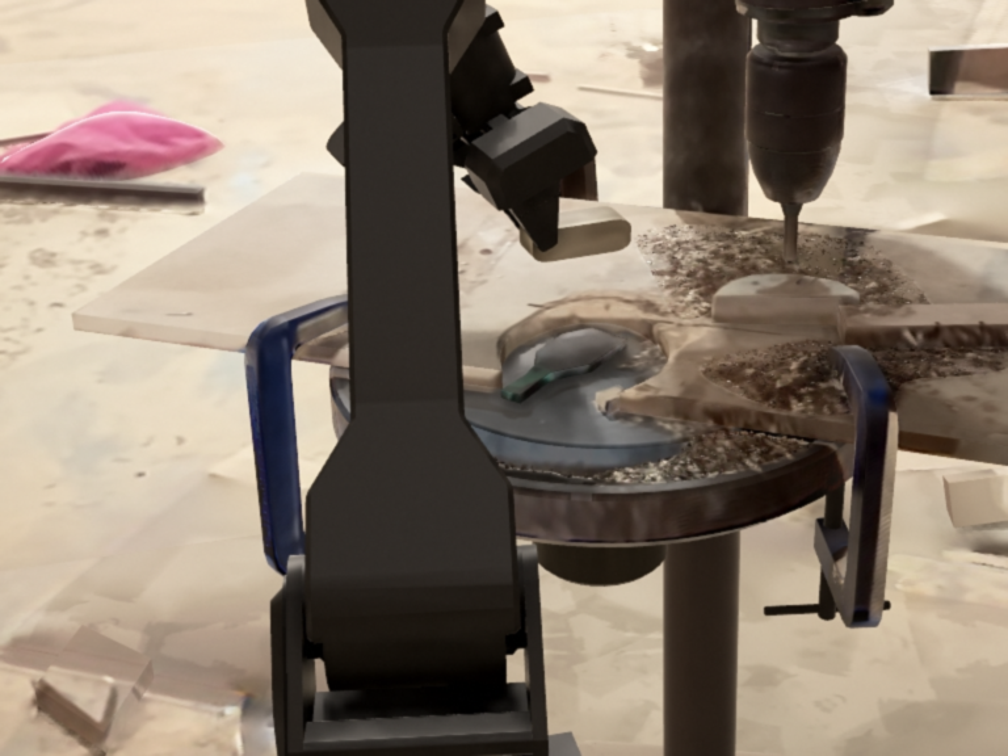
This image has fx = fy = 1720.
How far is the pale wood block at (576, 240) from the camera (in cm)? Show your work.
Actual size ≈ 2.9 cm
Opposite edges: (572, 211), (579, 257)
Apparent size = √((579 - 572)² + (257 - 211)²) = 47 px
Depth = focal length × actual size / apparent size = 1720 × 2.9 / 47 = 106.1 cm
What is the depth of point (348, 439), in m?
0.574
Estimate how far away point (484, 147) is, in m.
0.904
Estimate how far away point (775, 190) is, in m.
0.953
